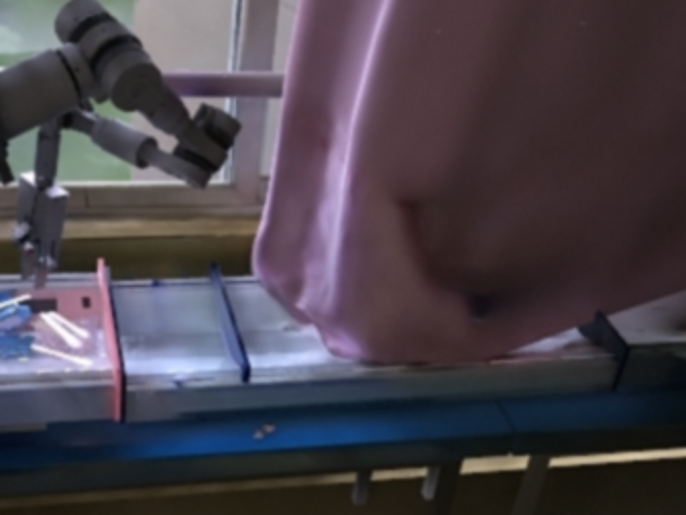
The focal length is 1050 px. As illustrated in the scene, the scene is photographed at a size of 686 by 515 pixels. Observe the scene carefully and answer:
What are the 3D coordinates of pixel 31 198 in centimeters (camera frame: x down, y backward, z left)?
(-10.6, -187.2, 56.0)

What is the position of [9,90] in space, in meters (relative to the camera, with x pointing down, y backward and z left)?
(-0.207, -1.303, 0.415)

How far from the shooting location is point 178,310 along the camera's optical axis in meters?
2.163

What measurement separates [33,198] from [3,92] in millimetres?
591

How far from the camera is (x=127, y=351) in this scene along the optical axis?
205.6 centimetres

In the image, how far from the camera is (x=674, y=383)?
2291mm

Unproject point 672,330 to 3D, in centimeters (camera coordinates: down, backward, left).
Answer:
(16.6, -238.6, -72.5)

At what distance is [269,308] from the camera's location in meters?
2.219

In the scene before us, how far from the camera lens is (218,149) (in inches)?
67.46

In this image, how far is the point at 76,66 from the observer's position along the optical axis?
52.76 inches

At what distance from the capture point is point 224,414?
197.3 centimetres

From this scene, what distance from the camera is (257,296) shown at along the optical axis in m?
2.230

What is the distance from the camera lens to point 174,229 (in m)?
2.275
